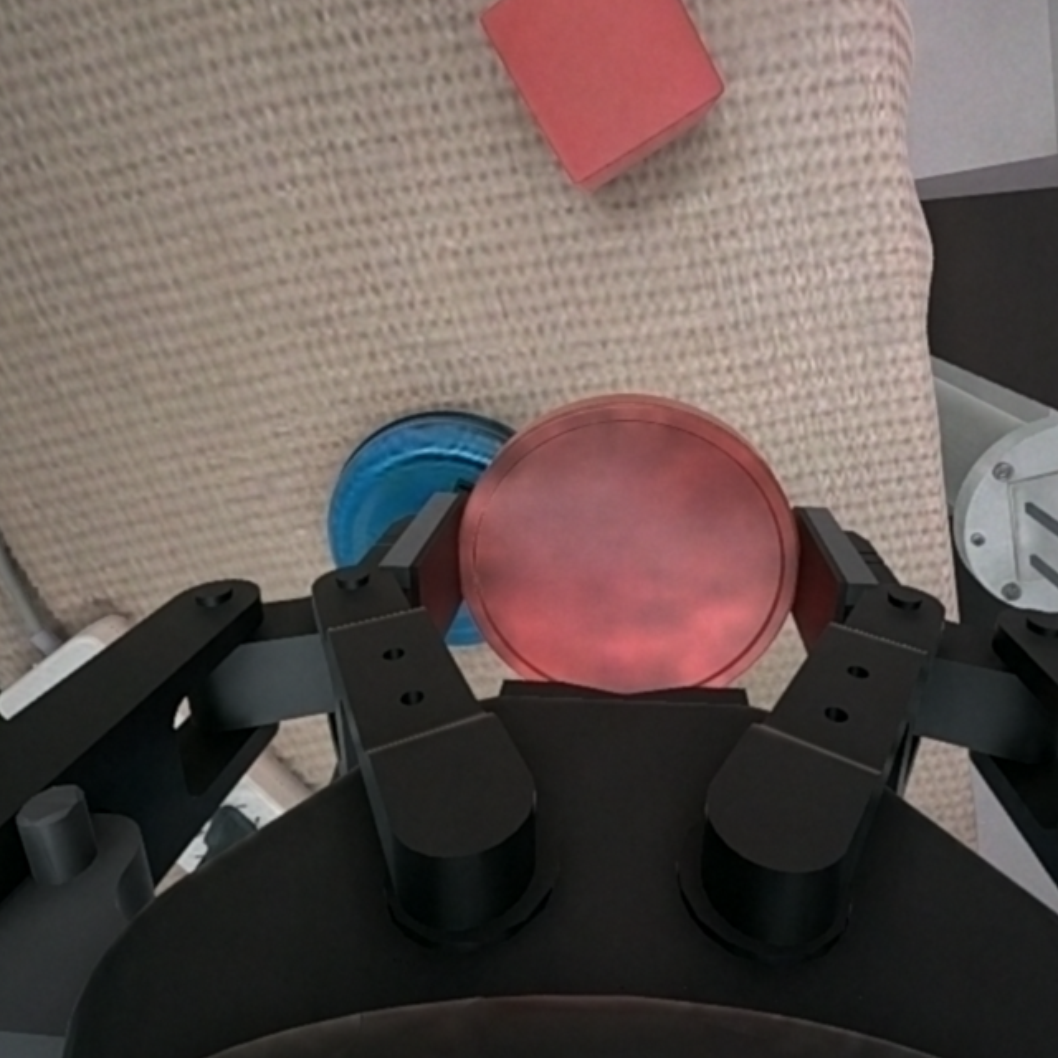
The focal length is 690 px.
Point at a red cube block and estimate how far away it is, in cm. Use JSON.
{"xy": [625, 43], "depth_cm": 26.9}
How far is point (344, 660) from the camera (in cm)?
8.0
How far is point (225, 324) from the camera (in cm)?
37.9
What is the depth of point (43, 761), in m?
0.070
